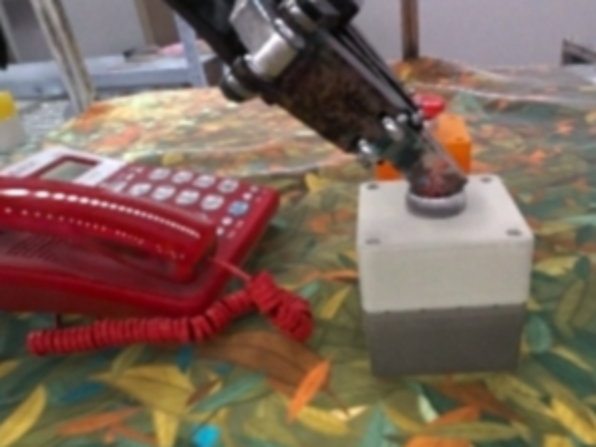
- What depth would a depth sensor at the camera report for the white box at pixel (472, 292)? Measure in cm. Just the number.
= 20.9
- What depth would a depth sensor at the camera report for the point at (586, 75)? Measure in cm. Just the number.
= 77.4
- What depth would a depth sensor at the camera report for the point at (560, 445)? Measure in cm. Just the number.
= 18.4
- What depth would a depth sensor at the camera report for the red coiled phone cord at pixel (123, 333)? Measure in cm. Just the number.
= 28.9
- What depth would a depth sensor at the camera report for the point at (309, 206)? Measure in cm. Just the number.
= 44.1
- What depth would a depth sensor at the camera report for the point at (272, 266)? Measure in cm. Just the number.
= 35.9
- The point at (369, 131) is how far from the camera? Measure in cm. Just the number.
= 18.9
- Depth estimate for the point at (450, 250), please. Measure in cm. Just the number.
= 20.1
